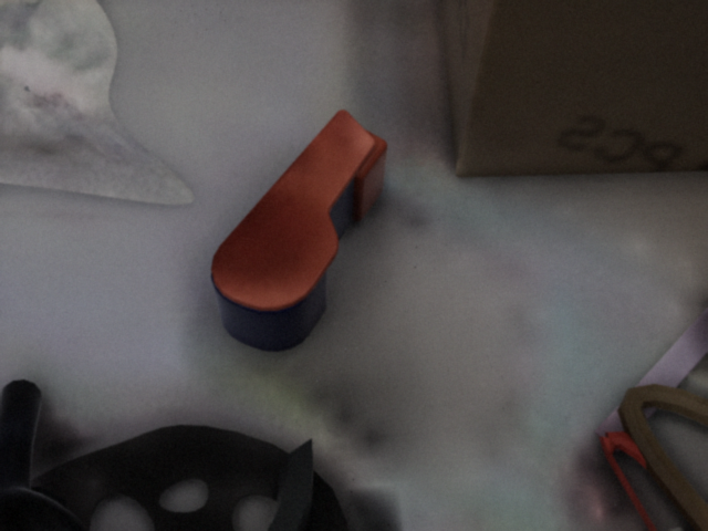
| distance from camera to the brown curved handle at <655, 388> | 637 millimeters. |
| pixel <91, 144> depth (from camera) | 695 millimeters. |
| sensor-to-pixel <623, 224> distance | 700 millimeters. |
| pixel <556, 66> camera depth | 601 millimeters. |
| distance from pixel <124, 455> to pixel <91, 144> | 204 millimeters. |
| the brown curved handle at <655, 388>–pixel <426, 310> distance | 143 millimeters. |
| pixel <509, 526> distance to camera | 616 millimeters. |
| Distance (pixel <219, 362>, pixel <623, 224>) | 272 millimeters. |
